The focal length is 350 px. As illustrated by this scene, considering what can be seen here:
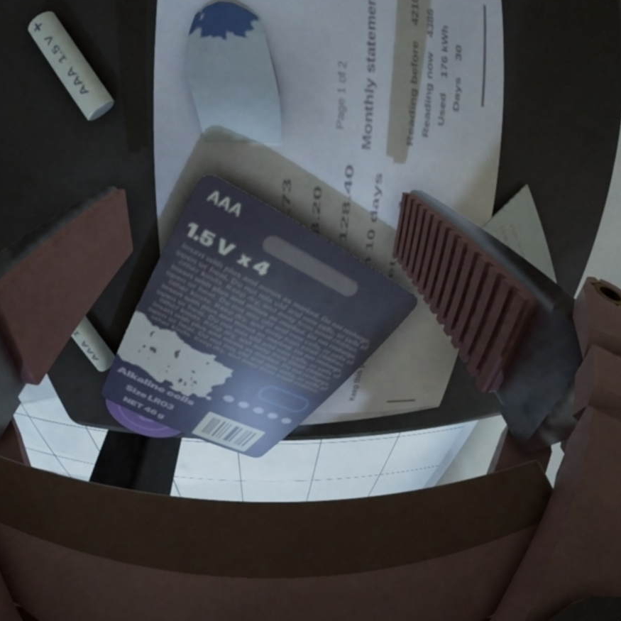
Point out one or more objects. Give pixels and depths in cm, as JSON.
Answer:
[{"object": "white battery", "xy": [92, 101], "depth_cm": 7.5}, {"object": "blue battery packet", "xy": [245, 313], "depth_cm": 11.8}, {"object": "white sheet", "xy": [350, 416], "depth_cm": 17.6}]

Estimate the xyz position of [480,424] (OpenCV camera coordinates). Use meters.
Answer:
(0.942, 0.633, 1.702)

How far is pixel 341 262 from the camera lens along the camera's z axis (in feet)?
0.36

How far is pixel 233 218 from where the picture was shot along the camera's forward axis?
98 millimetres

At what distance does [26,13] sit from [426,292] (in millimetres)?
157

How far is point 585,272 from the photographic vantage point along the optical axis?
1.01m

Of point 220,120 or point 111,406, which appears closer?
point 220,120

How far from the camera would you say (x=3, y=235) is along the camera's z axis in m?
0.10

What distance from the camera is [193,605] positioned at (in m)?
0.01

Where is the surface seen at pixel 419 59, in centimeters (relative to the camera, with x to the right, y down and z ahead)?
(3.9, -7.8, 8.8)

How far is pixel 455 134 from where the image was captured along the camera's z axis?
10.3cm

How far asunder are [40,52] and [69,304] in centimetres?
9.6

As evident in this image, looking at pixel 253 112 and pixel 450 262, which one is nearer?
pixel 450 262

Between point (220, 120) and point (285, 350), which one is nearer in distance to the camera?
point (220, 120)

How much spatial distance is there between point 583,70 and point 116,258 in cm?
19.0

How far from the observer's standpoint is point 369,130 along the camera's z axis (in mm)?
100

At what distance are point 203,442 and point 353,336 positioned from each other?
70.37 inches

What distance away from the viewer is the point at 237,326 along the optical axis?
0.12 m
